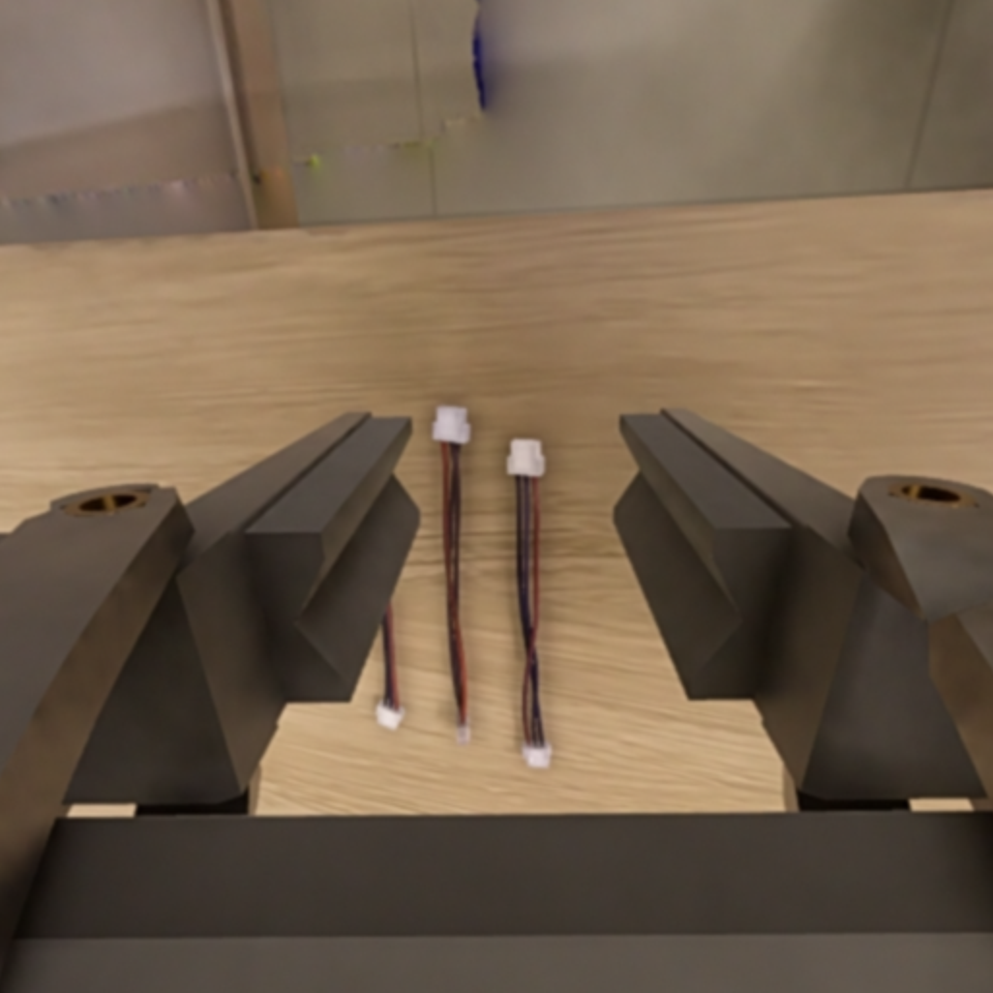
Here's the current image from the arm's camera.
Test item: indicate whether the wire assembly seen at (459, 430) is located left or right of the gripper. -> Left
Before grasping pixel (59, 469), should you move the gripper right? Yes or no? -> No
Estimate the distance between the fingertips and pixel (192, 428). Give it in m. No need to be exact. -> Around 0.14 metres
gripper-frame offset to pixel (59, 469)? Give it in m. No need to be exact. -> 0.18 metres left, 0.03 metres down, 0.11 metres forward
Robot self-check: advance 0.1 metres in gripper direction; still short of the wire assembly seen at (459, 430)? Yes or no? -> No
